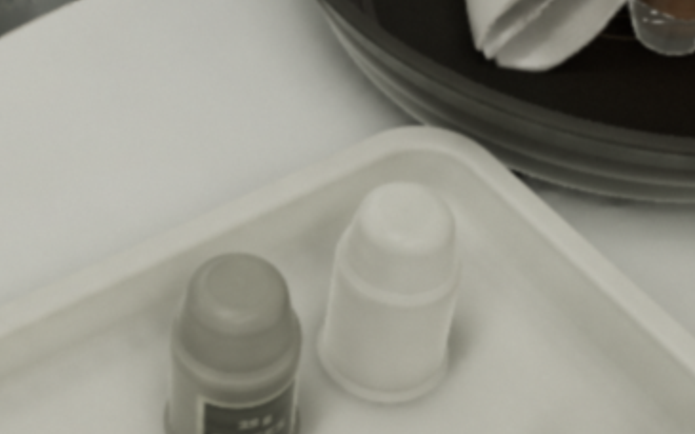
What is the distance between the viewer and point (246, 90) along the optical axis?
52.8 cm

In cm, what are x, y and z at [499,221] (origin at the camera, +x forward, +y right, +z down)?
(46.2, 5.5, 0.2)

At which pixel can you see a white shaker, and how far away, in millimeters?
(408, 275), 379 millimeters

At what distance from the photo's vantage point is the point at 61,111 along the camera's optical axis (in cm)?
50.9

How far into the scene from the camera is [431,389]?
42.3 centimetres

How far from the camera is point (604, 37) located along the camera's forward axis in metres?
0.564

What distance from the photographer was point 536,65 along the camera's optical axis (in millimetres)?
541

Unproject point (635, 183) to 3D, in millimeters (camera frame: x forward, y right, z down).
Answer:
(473, 105, -13)

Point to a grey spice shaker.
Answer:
(259, 339)

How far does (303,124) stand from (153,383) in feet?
0.480

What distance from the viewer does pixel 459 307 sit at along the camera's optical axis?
0.451m

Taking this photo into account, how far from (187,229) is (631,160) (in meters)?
0.159

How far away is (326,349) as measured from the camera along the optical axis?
424 millimetres

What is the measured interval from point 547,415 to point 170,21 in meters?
0.249

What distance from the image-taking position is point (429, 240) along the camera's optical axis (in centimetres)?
37.6

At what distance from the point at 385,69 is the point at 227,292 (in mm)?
160
